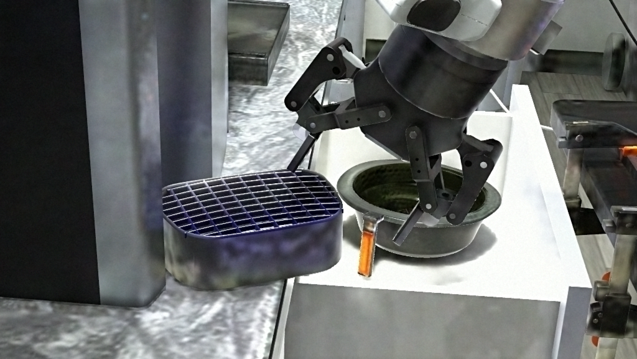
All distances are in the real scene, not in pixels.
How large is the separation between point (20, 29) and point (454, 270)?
63.7 cm

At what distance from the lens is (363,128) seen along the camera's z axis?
0.71 meters

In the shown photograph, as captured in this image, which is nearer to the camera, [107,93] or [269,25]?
[107,93]

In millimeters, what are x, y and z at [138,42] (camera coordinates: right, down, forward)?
(-110, -83, 624)

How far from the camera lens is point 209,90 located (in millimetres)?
806

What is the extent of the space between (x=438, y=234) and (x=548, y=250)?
0.19 meters

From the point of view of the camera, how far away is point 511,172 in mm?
1217

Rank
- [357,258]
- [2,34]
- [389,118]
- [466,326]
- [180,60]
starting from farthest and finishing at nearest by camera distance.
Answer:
[357,258], [466,326], [180,60], [389,118], [2,34]

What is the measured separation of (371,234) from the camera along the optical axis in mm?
1087

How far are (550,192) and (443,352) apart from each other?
0.669 feet

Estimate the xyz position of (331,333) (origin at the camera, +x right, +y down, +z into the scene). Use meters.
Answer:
(0.012, 0.134, 0.893)

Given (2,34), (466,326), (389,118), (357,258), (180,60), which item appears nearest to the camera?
(2,34)

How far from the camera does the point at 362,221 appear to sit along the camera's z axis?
1150mm

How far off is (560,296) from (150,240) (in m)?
0.37

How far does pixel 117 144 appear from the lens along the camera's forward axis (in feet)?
2.12

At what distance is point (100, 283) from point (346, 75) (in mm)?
218

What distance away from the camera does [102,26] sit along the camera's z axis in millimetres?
614

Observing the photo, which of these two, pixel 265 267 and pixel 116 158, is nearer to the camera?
pixel 116 158

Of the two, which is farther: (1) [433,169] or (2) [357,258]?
(2) [357,258]

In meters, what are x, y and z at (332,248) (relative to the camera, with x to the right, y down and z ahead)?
(0.010, 0.051, 0.749)

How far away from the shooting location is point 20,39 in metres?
0.62

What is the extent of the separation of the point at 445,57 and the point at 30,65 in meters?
0.26

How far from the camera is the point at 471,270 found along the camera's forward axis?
3.713ft
